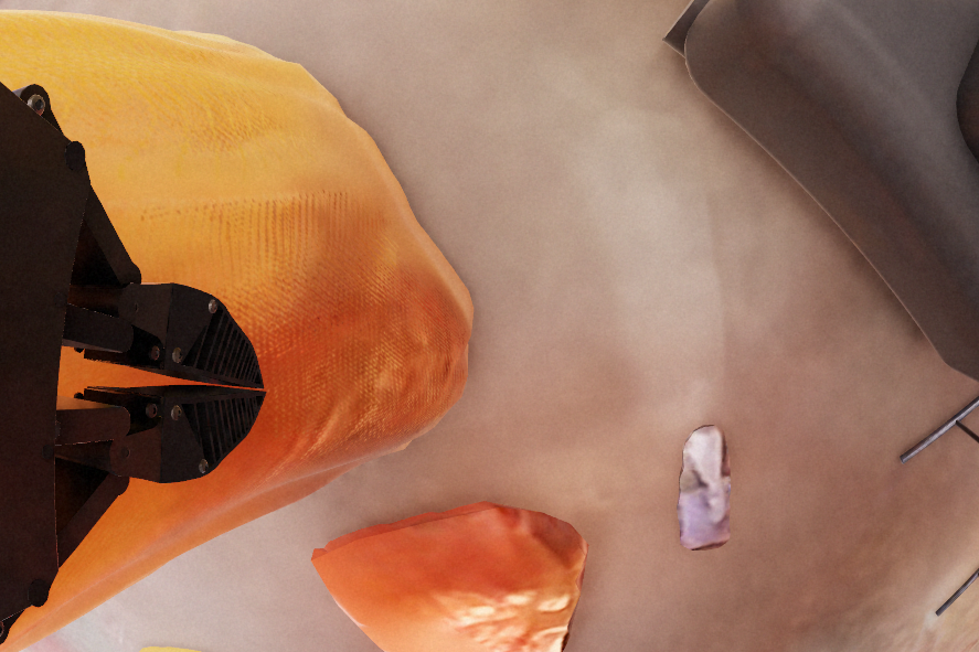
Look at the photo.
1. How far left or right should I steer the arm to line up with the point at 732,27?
9.9 in to the right
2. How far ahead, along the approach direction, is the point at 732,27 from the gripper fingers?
3.1 in
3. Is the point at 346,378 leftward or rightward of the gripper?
Right
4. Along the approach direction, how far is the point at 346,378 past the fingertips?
4.2 in
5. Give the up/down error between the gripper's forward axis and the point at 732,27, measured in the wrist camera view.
8.8 in up
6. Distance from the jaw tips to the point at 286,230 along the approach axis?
2.6 in
